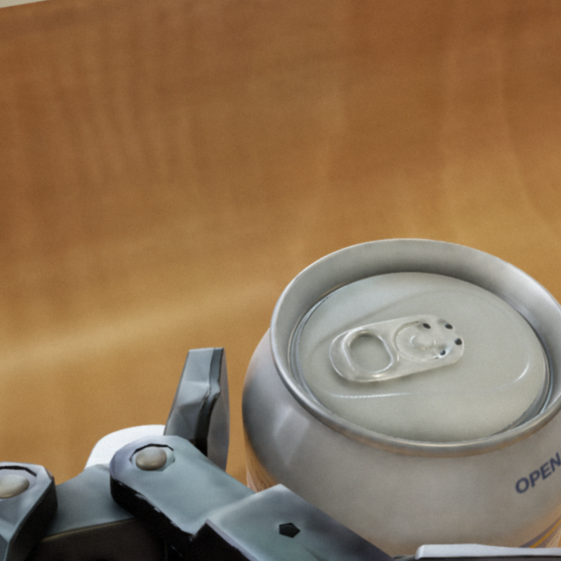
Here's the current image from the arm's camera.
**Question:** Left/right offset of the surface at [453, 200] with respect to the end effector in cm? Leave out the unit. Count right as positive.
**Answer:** 3.7

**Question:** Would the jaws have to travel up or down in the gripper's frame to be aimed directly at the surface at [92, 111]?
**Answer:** up

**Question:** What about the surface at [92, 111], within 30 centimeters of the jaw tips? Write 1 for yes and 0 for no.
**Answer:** 1

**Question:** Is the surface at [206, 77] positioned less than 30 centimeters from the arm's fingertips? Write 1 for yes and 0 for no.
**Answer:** 1

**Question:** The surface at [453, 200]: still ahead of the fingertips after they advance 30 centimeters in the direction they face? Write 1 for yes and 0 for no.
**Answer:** 0

